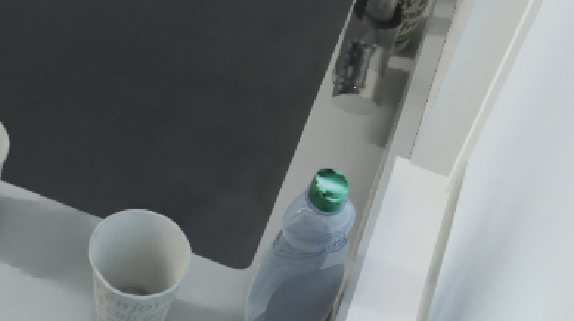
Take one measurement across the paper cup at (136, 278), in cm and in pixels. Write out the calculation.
Real size ≈ 7.9 cm
Edges: (93, 278), (184, 278)
Size in the image = 184 - 93 = 91 px
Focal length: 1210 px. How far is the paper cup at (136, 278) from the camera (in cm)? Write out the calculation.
Distance = focal length · real size / size in the image = 1210 · 7.9 / 91 = 105.0 cm
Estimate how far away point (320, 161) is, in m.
1.25
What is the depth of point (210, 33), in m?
1.42
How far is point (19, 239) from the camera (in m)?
1.16
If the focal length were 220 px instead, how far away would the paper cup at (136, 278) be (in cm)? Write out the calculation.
Distance = focal length · real size / size in the image = 220 · 7.9 / 91 = 19.1 cm
